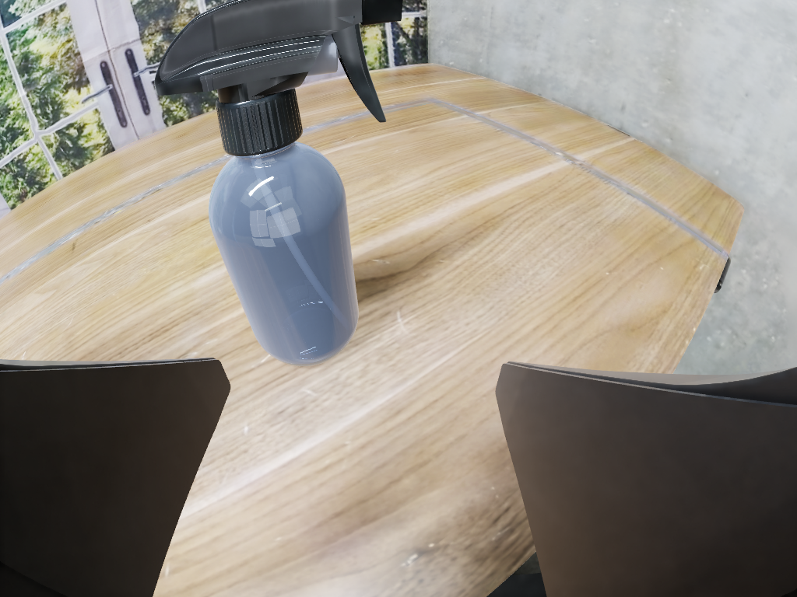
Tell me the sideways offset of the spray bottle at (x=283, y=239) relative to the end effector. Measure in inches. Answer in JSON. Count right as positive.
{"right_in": -1.3}
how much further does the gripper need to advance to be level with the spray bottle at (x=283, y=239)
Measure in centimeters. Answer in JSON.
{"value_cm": 5.6}
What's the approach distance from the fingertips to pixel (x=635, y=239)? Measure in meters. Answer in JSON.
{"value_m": 0.205}
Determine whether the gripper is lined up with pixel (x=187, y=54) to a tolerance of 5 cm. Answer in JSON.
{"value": false}
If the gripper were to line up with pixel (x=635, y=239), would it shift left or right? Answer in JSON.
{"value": "right"}
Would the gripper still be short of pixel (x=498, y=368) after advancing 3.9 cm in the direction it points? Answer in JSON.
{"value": true}
